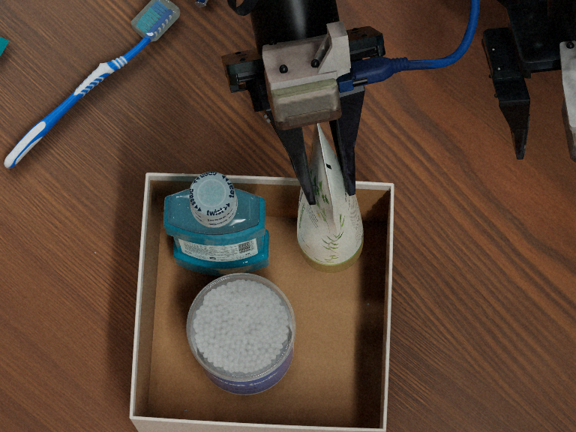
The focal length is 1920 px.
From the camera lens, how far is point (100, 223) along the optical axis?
151.0 cm

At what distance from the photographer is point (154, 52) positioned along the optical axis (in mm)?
1547

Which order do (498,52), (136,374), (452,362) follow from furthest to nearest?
(452,362)
(136,374)
(498,52)

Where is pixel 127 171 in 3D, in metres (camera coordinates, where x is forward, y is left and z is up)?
(1.521, 0.128, 0.035)

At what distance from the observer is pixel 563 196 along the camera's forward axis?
1.508 m

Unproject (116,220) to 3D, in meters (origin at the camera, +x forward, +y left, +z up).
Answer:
(1.511, 0.135, -0.003)

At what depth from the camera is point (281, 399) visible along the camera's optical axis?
4.816 ft

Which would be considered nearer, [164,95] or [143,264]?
[143,264]

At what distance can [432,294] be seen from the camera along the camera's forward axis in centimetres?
148.9

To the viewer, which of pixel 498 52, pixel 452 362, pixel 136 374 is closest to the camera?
pixel 498 52

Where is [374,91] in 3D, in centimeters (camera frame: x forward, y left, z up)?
(153.4, -6.9, 10.0)

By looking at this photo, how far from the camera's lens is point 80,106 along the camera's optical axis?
1536 mm

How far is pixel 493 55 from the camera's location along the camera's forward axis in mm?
1253

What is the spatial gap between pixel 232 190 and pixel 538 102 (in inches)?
12.51

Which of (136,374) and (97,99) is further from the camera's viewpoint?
(97,99)

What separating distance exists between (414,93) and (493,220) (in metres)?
0.121

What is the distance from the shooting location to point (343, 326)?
148.2cm

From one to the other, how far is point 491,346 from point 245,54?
1.176 feet

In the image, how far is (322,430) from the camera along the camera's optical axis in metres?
1.365

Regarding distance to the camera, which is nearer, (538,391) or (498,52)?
(498,52)

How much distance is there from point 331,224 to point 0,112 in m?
0.395

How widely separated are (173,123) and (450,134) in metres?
0.221

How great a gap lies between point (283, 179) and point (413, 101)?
0.172 metres
